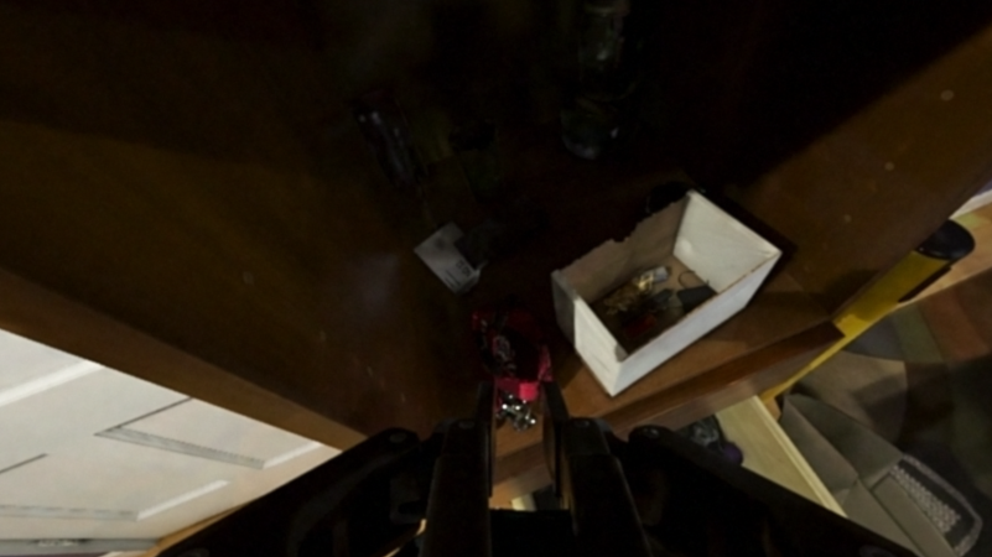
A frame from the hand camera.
Estimate the distance between the fingertips and the pink collar @ (487, 319). No need to be exact. Don't use digits.

Twenty centimetres.

Estimate the distance between the fingertips and the dark rounded container @ (588, 116). No need to be exact. Don't use digits.

Thirty-six centimetres.

Estimate the distance between the fingertips and the spot at pixel (337, 256). No need to be exact. Don't use digits.

Fourteen centimetres.

Estimate the distance between the fingertips and the jar @ (603, 5). No need to be exact. Don't use digits.

Thirty-seven centimetres.

Estimate the distance between the fingertips and the white open box @ (611, 264). No need to be exact. Don't use digits.

Twenty centimetres.

Estimate the distance between the fingertips and the dark rectangular block @ (519, 214). No need to be exact. Don't use digits.

Thirty centimetres.

Need the left-right offset of the glass @ (465, 138) wrt the fingertips. No need to be exact. Don't use digits.

Five centimetres left.

